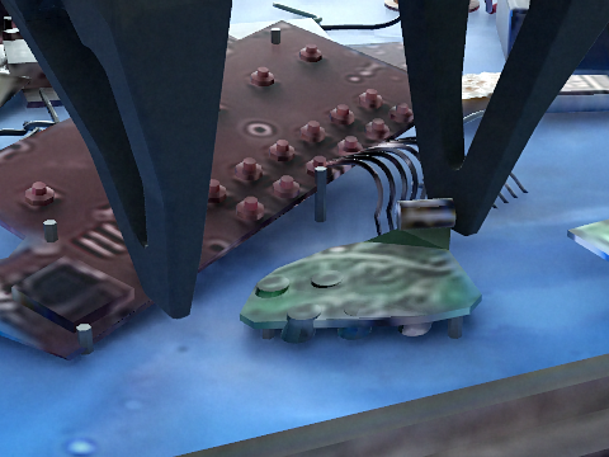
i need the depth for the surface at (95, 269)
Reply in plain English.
The camera is 24.9 centimeters from the surface at (95, 269).

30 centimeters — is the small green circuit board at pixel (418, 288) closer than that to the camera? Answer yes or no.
Yes

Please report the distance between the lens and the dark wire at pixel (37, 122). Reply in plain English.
Roughly 34.3 centimeters from the viewpoint.

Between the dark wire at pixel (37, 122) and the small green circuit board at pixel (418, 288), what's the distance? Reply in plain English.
About 15.0 centimeters apart.

